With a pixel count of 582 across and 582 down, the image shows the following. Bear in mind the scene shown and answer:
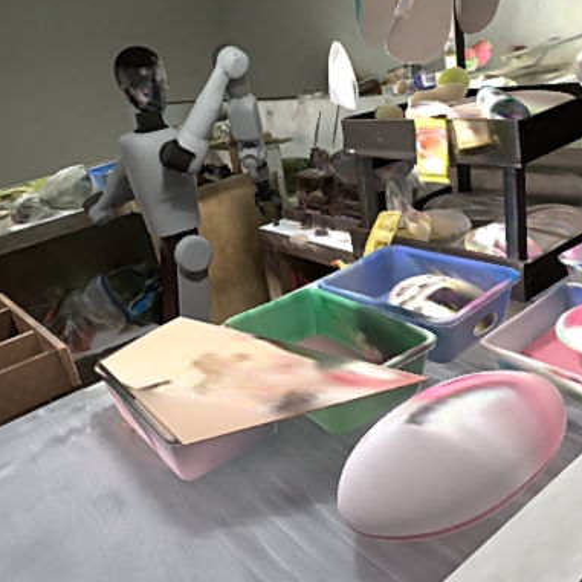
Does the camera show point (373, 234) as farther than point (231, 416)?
Yes

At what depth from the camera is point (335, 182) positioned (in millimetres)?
2287

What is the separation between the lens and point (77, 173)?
3.27 meters

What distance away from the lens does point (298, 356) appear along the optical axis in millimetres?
1171

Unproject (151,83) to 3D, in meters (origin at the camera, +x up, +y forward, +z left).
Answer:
(0.710, 2.040, 0.476)

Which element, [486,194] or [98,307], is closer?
[486,194]

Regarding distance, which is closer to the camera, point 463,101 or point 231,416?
point 231,416

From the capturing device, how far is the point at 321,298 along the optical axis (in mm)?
1459

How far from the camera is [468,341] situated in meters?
1.32

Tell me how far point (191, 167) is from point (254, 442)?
1121 millimetres

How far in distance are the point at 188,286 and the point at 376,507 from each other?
1555 mm

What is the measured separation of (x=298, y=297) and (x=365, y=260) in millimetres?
243

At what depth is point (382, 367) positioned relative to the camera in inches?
42.73

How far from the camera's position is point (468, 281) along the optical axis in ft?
4.89

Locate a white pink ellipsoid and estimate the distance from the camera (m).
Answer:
[517,420], 0.919 m

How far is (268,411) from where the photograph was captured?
1.02 m

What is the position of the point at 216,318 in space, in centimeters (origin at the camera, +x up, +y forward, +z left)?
(-14.1, 311.7, 38.5)

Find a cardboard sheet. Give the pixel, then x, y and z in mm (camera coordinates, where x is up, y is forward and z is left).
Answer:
[173, 365], at (-151, 1226, 237)

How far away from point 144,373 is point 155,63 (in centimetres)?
125.8
